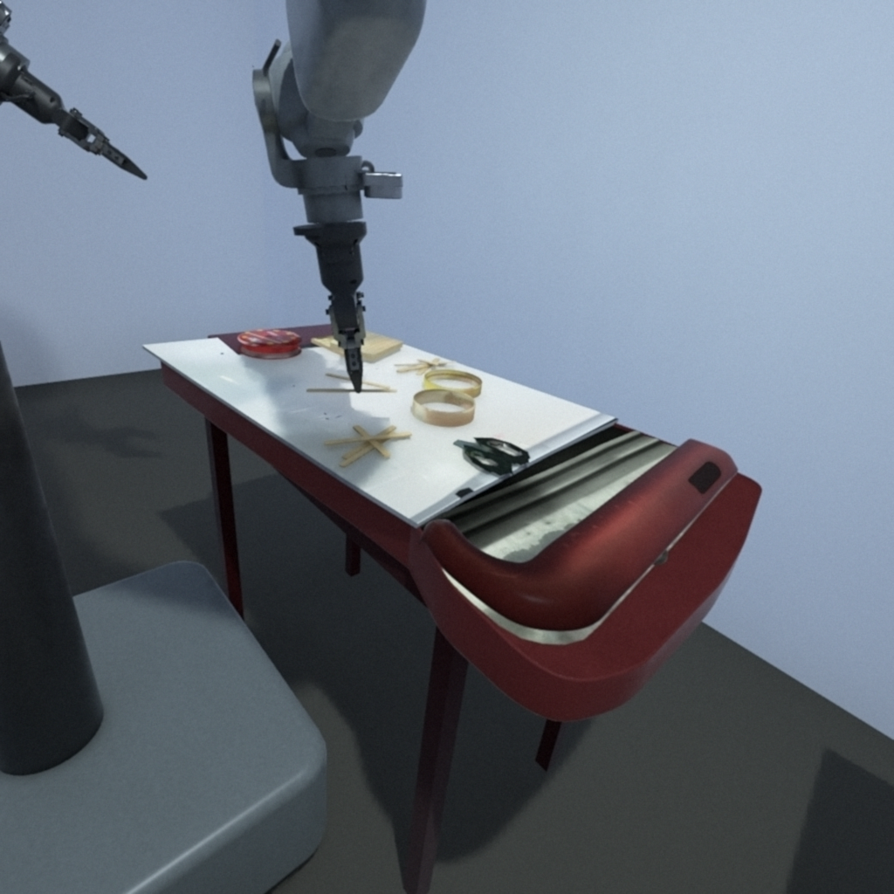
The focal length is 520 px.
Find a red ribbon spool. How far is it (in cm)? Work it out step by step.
Location: (257, 339)
Edges: (242, 344), (298, 344)
Apparent size = 298 - 242 = 56 px
Physical size ~ 9.3 cm
Distance from the camera = focal length * physical size / apparent size = 520 * 9.3 / 56 = 86.4 cm
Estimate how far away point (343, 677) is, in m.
1.17
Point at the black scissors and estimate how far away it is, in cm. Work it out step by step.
Location: (504, 457)
Edges: (453, 444), (523, 464)
Apparent size = sqrt((523 - 453)**2 + (464 - 444)**2) = 73 px
Physical size ~ 9.5 cm
Distance from the camera = focal length * physical size / apparent size = 520 * 9.5 / 73 = 67.7 cm
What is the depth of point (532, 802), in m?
0.97
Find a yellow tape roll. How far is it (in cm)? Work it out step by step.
Location: (454, 374)
Edges: (424, 376), (481, 386)
Apparent size = sqrt((481 - 424)**2 + (386 - 376)**2) = 58 px
Physical size ~ 9.8 cm
Distance from the camera = focal length * physical size / apparent size = 520 * 9.8 / 58 = 87.9 cm
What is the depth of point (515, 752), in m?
1.05
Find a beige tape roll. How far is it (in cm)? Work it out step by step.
Location: (432, 395)
Edges: (412, 407), (475, 407)
Apparent size = 475 - 412 = 63 px
Physical size ~ 8.9 cm
Distance from the camera = focal length * physical size / apparent size = 520 * 8.9 / 63 = 73.5 cm
